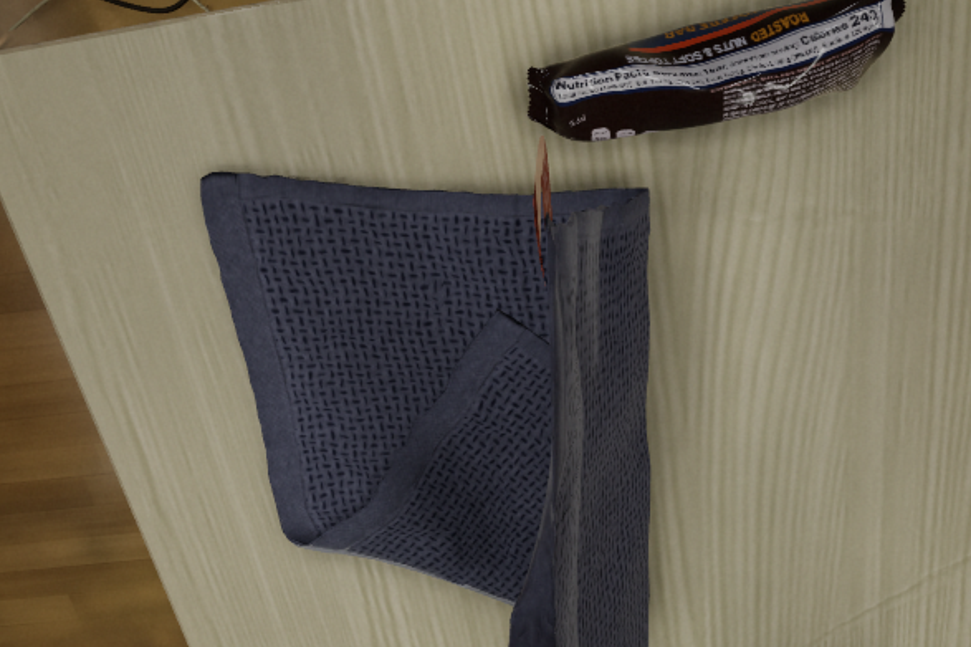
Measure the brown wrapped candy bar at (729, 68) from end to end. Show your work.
Real size ≈ 12.3 cm
Edge pixels: (527, 112), (894, 33)
Size in pixels = √((894 − 527)² + (112 − 33)²) = 375 px
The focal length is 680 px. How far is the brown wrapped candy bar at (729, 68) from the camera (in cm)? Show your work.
Depth = focal length × real size ÷ size in pixels = 680 × 12.3 ÷ 375 = 22.3 cm
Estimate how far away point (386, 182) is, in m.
0.27
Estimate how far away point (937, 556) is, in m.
0.33
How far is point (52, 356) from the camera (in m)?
1.06
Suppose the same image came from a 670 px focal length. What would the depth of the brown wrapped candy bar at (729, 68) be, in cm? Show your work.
Depth = focal length × real size ÷ size in pixels = 670 × 12.3 ÷ 375 = 22.0 cm
